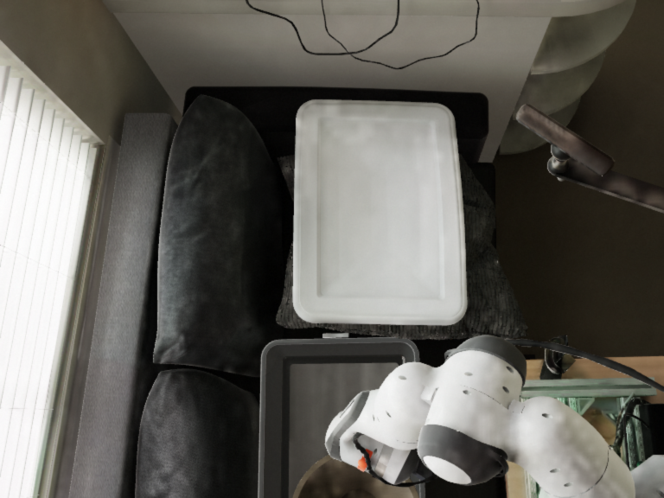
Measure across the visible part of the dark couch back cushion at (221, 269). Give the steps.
True span: about 66.3 cm
Opposite edges: (217, 369), (230, 103)
Span in the image = sqrt((230 - 217)^2 + (369 - 103)^2) = 266 px
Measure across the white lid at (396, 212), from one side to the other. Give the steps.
True span: about 41.6 cm
Opposite edges: (293, 212), (463, 212)
Span in the image = 463 - 293 = 170 px
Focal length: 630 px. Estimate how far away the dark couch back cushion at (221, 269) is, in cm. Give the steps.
Distance = focal length * true span / span in the image = 630 * 66.3 / 266 = 157.0 cm
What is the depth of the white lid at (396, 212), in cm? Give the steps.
Distance = focal length * true span / span in the image = 630 * 41.6 / 170 = 154.2 cm
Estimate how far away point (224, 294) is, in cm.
146.1
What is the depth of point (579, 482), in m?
0.816
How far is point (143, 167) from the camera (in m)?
1.545
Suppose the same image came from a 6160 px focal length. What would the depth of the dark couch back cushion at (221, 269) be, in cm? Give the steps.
Distance = focal length * true span / span in the image = 6160 * 66.3 / 266 = 1535.4 cm
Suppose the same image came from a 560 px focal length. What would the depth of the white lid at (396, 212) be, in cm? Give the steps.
Distance = focal length * true span / span in the image = 560 * 41.6 / 170 = 137.0 cm
